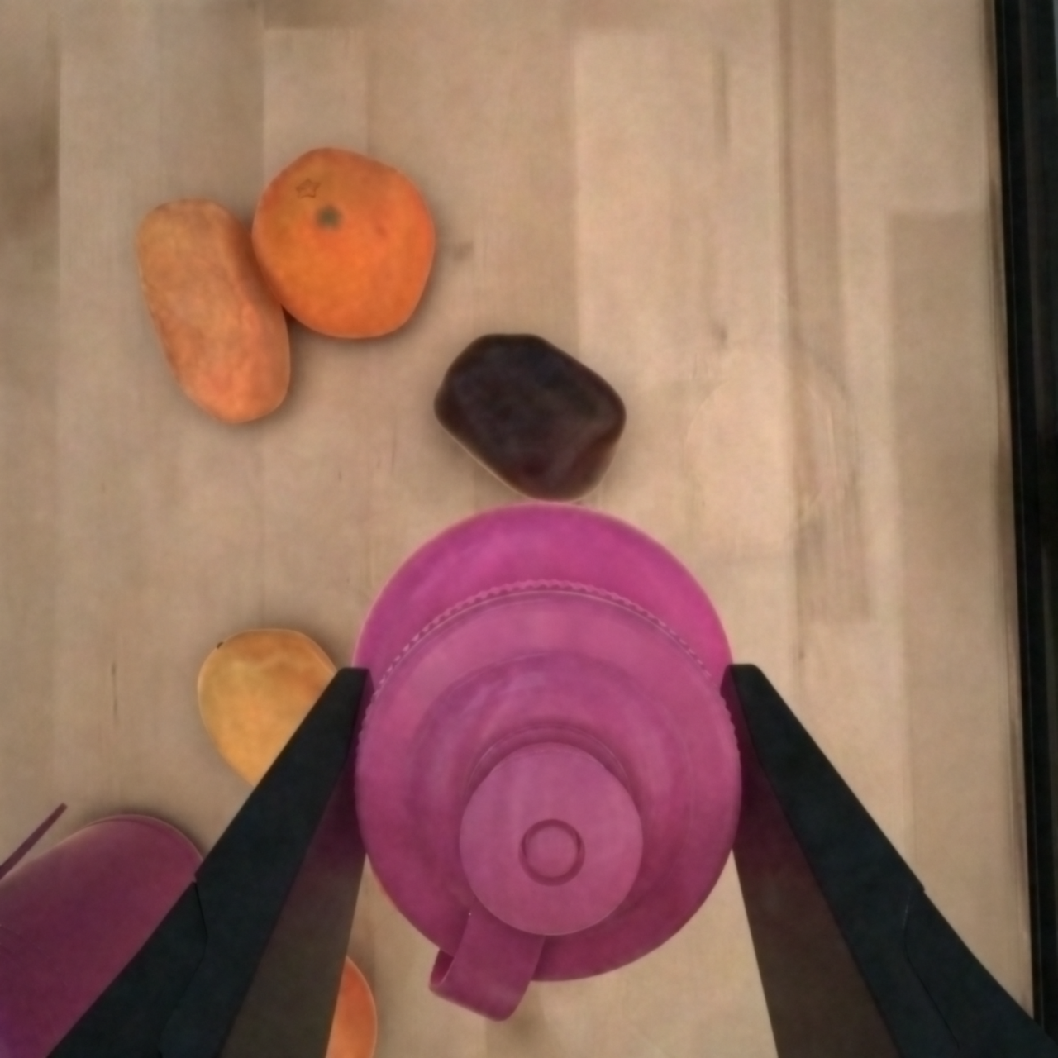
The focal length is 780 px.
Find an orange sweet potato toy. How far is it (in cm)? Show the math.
Pixel: (221, 374)
Opposite edges: (177, 199), (251, 419)
Apparent size = √((251 - 177)² + (419 - 199)²) = 232 px
True size ≈ 8.9 cm
Depth = focal length · true size / apparent size = 780 · 8.9 / 232 = 29.9 cm
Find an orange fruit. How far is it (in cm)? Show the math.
Pixel: (363, 225)
Opposite edges: (255, 214), (428, 272)
Apparent size = √((428 - 255)² + (272 - 214)²) = 182 px
True size ≈ 7.0 cm
Depth = focal length · true size / apparent size = 780 · 7.0 / 182 = 30.0 cm
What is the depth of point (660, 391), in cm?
34.7
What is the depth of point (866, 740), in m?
0.341
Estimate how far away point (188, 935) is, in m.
0.074
